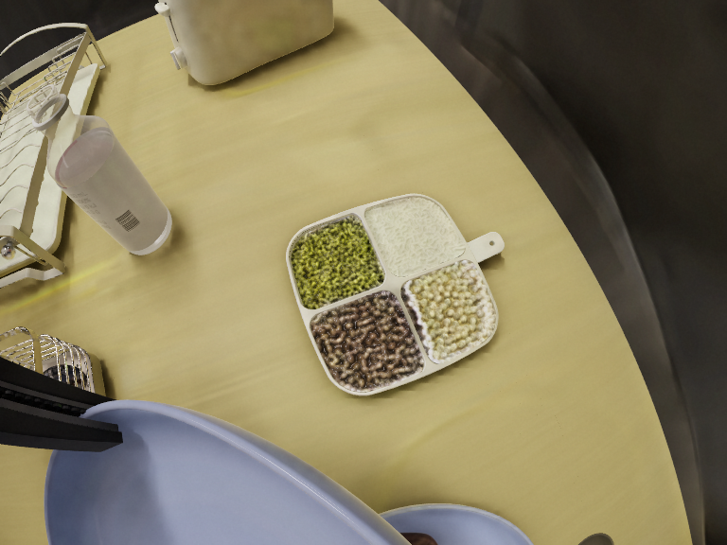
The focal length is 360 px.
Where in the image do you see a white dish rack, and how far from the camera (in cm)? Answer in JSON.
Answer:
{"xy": [12, 234], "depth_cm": 23.1}

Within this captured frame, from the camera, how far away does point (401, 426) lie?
28.1 cm

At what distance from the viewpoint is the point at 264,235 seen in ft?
1.12

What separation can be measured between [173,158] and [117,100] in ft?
0.66

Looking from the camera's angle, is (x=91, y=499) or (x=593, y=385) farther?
(x=593, y=385)

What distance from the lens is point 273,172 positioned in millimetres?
371

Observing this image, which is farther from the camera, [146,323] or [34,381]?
[146,323]

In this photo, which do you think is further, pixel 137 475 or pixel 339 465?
pixel 339 465

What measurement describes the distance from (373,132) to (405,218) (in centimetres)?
12.9

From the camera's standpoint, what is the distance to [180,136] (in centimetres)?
39.1

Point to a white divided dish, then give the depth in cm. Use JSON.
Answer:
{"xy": [392, 282], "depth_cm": 30.9}

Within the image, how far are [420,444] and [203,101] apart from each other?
473 millimetres

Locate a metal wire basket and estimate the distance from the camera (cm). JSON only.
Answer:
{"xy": [91, 363], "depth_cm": 26.1}

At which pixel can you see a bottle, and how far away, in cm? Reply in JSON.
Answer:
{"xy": [95, 188], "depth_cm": 22.1}

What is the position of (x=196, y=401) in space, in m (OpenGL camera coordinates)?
(-0.145, -0.112, -0.279)

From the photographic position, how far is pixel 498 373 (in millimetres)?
301

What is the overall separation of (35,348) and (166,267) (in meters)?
0.16

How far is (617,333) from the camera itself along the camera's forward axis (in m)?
0.32

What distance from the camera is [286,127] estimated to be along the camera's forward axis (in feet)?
1.30

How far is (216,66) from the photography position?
388 millimetres

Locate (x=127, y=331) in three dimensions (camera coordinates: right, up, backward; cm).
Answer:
(-22.9, -5.7, -29.8)
